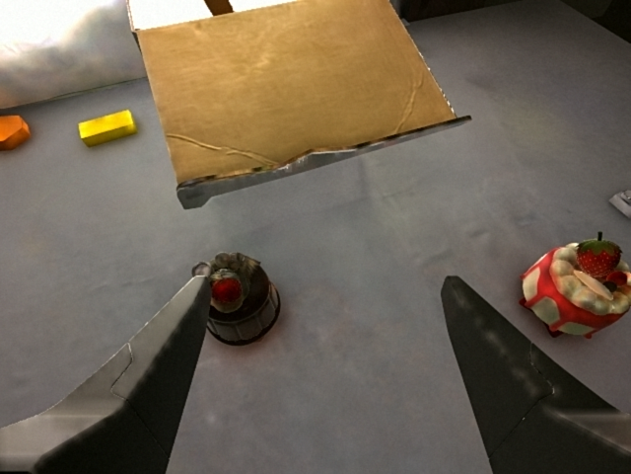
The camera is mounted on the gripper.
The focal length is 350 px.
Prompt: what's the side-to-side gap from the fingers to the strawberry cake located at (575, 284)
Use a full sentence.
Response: The left-right offset of the strawberry cake located at (575, 284) with respect to the end effector is 17.8cm to the right.

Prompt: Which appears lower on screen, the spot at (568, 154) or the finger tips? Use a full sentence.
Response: The finger tips are lower in the image.

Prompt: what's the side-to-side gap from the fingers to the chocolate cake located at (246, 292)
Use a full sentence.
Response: The left-right offset of the chocolate cake located at (246, 292) with respect to the end effector is 5.1cm to the left.

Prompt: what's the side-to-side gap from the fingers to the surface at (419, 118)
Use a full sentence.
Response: The left-right offset of the surface at (419, 118) with respect to the end effector is 6.2cm to the right.

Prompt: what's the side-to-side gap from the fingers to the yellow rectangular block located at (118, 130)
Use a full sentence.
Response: The left-right offset of the yellow rectangular block located at (118, 130) with respect to the end effector is 23.8cm to the left.

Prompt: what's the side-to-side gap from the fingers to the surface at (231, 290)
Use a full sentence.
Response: The left-right offset of the surface at (231, 290) with respect to the end effector is 5.8cm to the left.

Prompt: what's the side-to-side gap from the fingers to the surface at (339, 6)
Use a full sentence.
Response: The left-right offset of the surface at (339, 6) with respect to the end effector is 1.3cm to the right.

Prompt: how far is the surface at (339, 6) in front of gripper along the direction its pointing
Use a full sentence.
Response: Looking down the gripper's axis, the fingertips are behind the surface at (339, 6) by 21.0cm.

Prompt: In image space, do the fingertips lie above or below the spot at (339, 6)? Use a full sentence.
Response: In the photo, the fingertips are below the spot at (339, 6).

